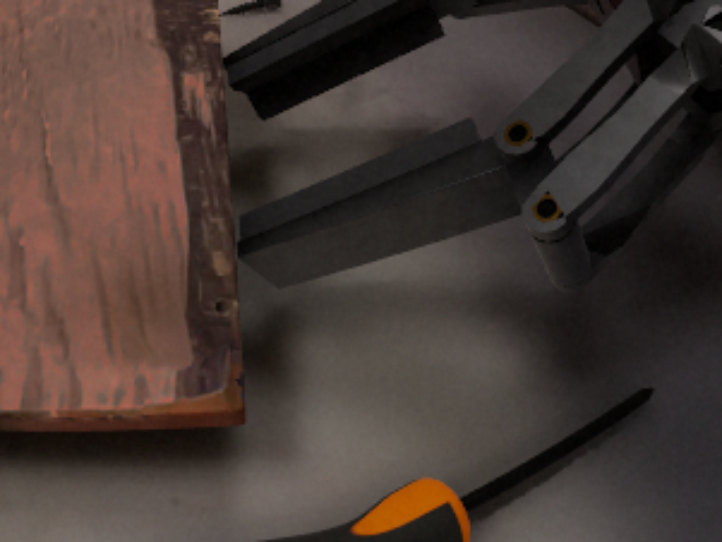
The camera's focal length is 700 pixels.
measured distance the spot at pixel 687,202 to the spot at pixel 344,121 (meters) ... 0.133
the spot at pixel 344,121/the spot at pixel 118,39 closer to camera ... spot at pixel 118,39
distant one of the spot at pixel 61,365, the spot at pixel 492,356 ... spot at pixel 492,356
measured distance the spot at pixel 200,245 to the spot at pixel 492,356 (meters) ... 0.091
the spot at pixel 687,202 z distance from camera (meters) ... 0.245
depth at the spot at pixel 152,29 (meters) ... 0.191
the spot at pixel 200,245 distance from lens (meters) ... 0.158
